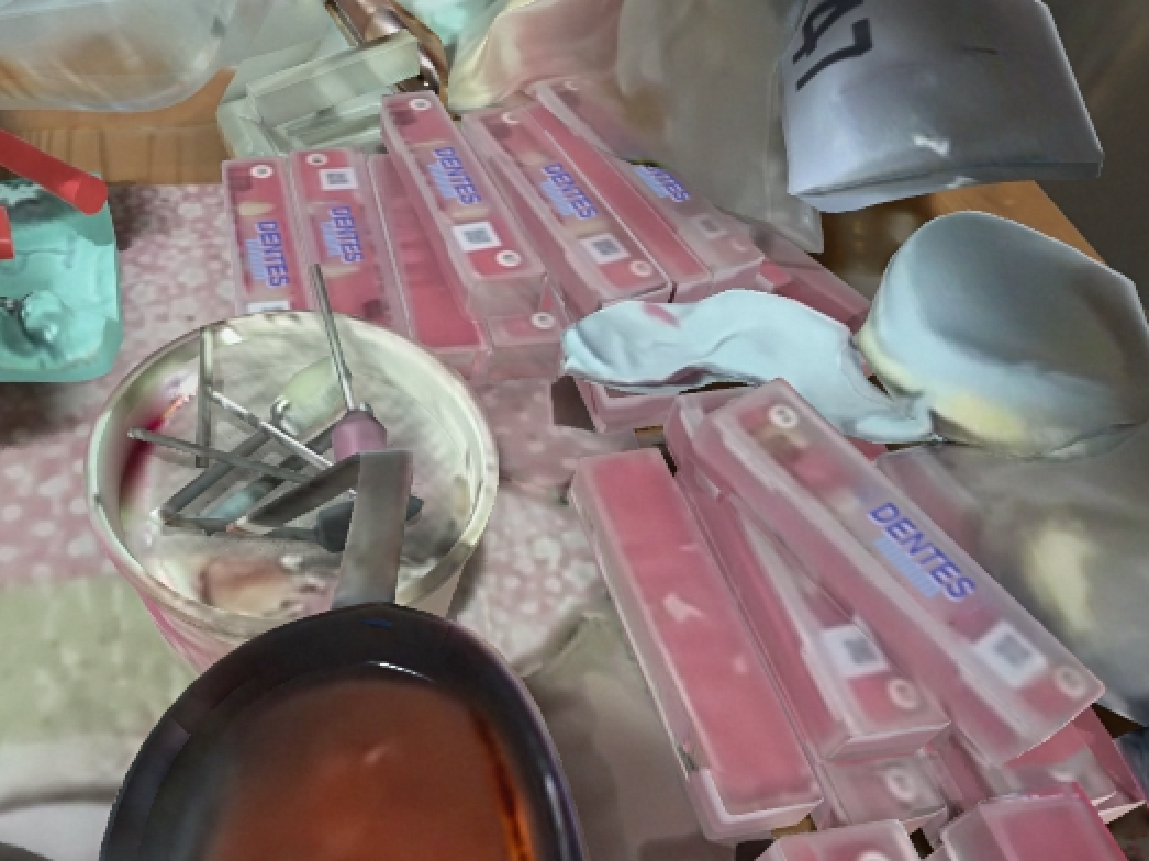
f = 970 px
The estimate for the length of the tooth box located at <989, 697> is 8.7 cm.
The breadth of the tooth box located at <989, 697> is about 2.6 cm.
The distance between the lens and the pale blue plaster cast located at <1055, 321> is 22.0 cm.
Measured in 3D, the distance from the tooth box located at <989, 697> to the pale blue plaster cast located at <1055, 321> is 9.8 cm.
